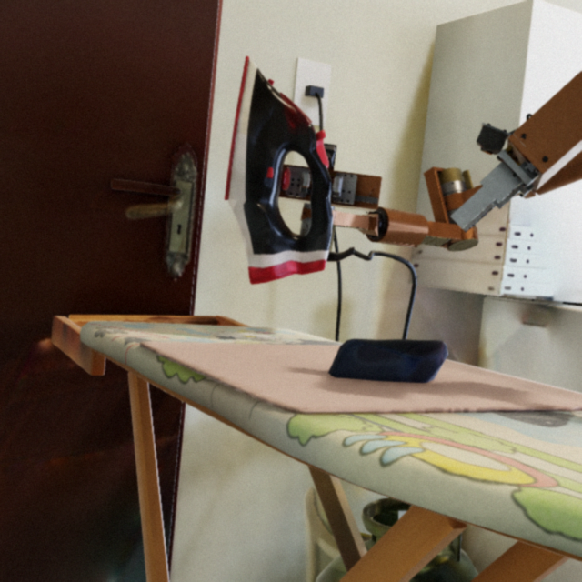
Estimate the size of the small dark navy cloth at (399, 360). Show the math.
Real span ≈ 10.8 cm
Endpoints: (334, 358), (443, 362)
Span in the image = √((443 - 334)² + (362 - 358)²) = 109 px
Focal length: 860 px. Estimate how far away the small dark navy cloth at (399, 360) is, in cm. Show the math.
Depth = focal length × real span / span in the image = 860 × 10.8 / 109 = 85.2 cm
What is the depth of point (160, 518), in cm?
92.7
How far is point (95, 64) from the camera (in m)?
1.363
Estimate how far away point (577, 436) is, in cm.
64.8
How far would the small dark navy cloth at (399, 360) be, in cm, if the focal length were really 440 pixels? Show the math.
Depth = focal length × real span / span in the image = 440 × 10.8 / 109 = 43.6 cm
